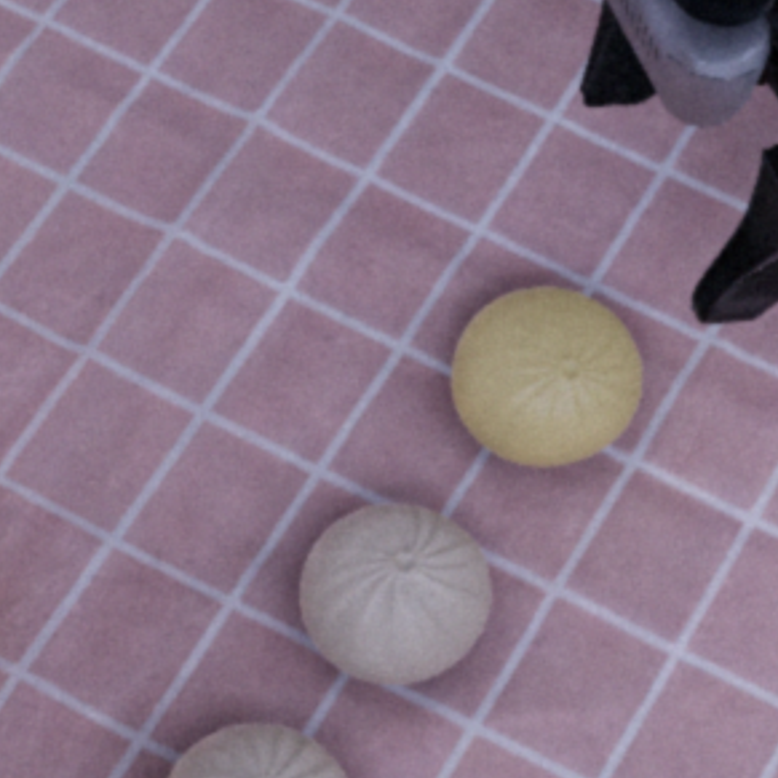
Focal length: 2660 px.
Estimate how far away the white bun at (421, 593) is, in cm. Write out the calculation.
True size ≈ 5.2 cm
Edges: (300, 593), (491, 593)
Size in pixels = 491 − 300 = 191 px
Distance from the camera = focal length × true size ÷ size in pixels = 2660 × 5.2 ÷ 191 = 72.4 cm
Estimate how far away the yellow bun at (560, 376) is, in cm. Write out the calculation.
True size ≈ 5.4 cm
Edges: (451, 376), (641, 376)
Size in pixels = 641 − 451 = 190 px
Distance from the camera = focal length × true size ÷ size in pixels = 2660 × 5.4 ÷ 190 = 75.6 cm
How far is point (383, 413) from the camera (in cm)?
78.1
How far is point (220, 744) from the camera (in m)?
0.699
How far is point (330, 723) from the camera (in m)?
0.737
